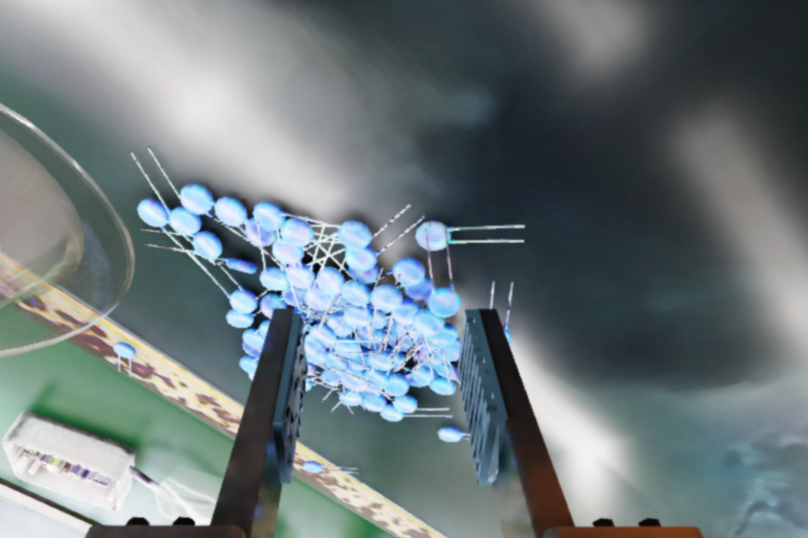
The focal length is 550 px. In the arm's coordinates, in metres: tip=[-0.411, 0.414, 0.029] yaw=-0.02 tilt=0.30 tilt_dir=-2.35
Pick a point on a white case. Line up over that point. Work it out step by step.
White case: at (61, 466)
Where the gripper would land: (416, 213)
Error right in the picture ≈ -0.277 m
Error up in the picture ≈ -0.308 m
Picture right, in the arm's axes = (cos(yaw), sin(yaw)) = (cos(-0.02), sin(-0.02)) = (1.000, -0.020)
Picture up, in the arm's axes = (-sin(yaw), cos(yaw)) = (0.020, 1.000)
Move = error right * picture right + error up * picture up = -0.277 * (1.000, -0.020) + (-0.308) * (0.020, 1.000) = (-0.283, -0.302) m
New position = tip + move = (-0.411, 0.414) + (-0.283, -0.302) = (-0.694, 0.112) m
Distance to move = sqrt((-0.283)^2 + (-0.302)^2) = 0.414 m
Lined up already (within 0.02 m)? 0.414 >= 0.02, so no
